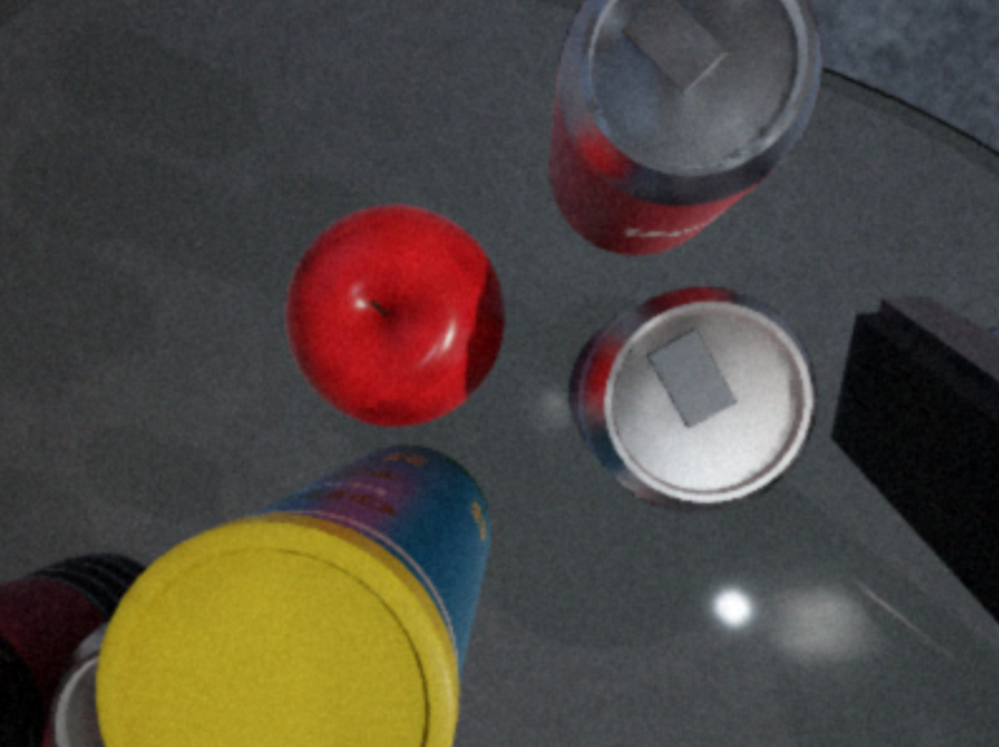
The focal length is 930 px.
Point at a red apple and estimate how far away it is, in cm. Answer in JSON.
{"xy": [406, 323], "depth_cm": 29.2}
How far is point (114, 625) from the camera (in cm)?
17.4
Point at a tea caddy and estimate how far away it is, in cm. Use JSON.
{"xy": [320, 715], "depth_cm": 17.1}
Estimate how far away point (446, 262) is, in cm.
29.0
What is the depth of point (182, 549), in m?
0.171
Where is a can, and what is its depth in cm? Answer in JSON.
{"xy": [688, 406], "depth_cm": 24.0}
